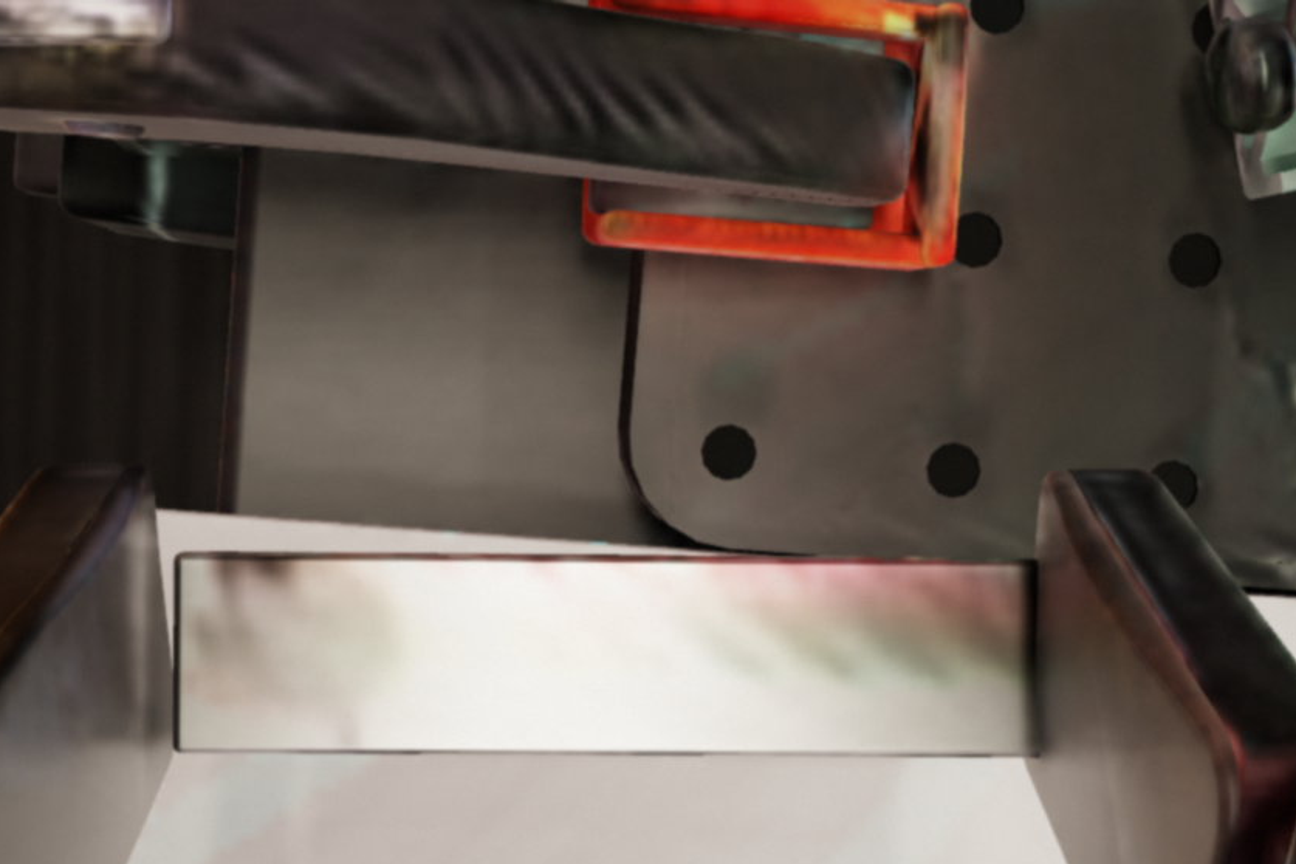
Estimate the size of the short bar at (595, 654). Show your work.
Actual size: about 5.6 cm
Endpoints: (173, 652), (1035, 657)
Apparent size = sqrt((1035 - 173)^2 + (657 - 652)^2) = 862 px
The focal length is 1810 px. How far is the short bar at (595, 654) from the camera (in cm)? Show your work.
Distance = focal length * actual size / apparent size = 1810 * 5.6 / 862 = 11.8 cm
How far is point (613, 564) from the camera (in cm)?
11.8
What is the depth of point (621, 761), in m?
0.203
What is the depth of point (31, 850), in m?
0.094
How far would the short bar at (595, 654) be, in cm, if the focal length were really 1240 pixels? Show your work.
Distance = focal length * actual size / apparent size = 1240 * 5.6 / 862 = 8.1 cm
